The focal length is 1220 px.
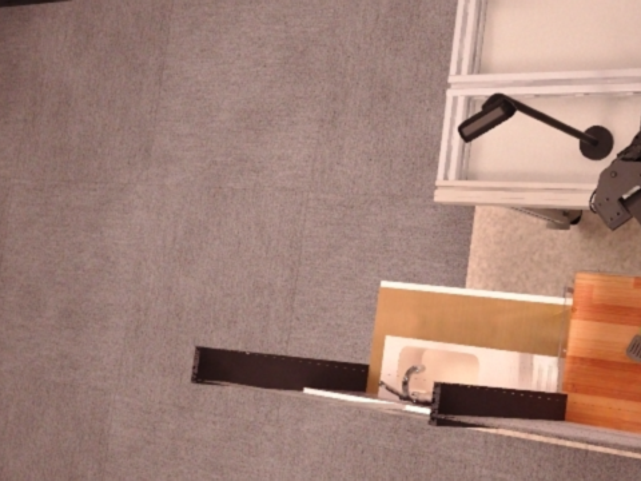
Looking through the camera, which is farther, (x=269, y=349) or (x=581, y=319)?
(x=269, y=349)

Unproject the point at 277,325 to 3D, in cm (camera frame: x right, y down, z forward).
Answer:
(-11.0, 21.4, 308.6)

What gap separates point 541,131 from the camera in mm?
2136

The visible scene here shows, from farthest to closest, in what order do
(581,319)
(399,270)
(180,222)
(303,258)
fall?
(180,222), (303,258), (399,270), (581,319)

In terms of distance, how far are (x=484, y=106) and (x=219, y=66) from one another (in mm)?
1672

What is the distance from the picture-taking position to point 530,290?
2.658 meters

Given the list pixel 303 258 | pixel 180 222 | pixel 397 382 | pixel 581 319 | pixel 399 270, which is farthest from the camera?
pixel 180 222

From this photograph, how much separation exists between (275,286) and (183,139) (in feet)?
1.814

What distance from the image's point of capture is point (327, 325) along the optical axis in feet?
9.801

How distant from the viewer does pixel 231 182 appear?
325.2cm

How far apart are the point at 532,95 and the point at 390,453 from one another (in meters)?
1.042

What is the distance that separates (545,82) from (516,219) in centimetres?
63.6

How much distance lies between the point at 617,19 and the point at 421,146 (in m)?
0.872

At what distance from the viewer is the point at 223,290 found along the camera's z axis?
3.214 metres

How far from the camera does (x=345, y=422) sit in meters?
2.914

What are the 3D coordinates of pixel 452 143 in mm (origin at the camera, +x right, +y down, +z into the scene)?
(239, -176, 2215)

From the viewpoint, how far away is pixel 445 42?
2892mm

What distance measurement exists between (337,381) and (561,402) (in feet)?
1.518

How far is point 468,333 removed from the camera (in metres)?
2.227

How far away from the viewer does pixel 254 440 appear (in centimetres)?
307.8

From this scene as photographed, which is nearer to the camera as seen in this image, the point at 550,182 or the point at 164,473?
the point at 550,182

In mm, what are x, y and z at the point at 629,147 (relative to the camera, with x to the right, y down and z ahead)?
(469, -141, 1842)

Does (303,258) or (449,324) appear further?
(303,258)
